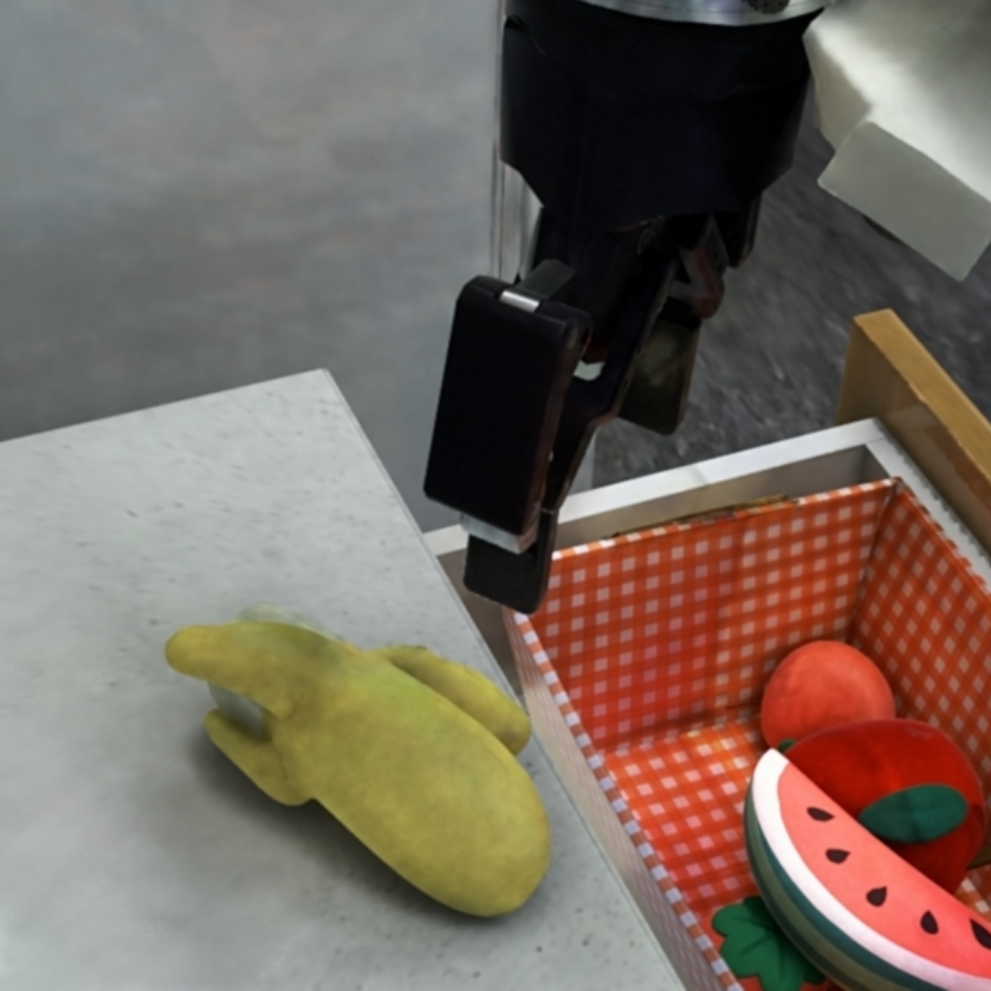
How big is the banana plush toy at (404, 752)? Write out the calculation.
Real size ≈ 12.3 cm
Endpoints: (199, 625), (551, 844)
Apparent size = √((551 - 199)² + (844 - 625)²) = 415 px
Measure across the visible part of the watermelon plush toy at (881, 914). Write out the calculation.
Real size ≈ 4.8 cm
Endpoints: (831, 979), (916, 870)
Apparent size = √((916 - 831)² + (979 - 870)²) = 138 px
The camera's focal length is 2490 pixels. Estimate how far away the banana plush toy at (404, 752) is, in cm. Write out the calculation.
Distance from the camera = focal length · real size / apparent size = 2490 · 12.3 / 415 = 73.8 cm
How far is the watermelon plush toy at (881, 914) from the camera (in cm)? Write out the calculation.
Distance from the camera = focal length · real size / apparent size = 2490 · 4.8 / 138 = 86.6 cm
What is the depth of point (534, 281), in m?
0.57
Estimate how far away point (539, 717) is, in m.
0.96
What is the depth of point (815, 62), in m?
0.54
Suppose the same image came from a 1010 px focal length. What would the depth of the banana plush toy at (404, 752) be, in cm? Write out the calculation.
Distance from the camera = focal length · real size / apparent size = 1010 · 12.3 / 415 = 29.9 cm
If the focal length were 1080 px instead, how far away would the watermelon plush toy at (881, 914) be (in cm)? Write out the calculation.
Distance from the camera = focal length · real size / apparent size = 1080 · 4.8 / 138 = 37.6 cm
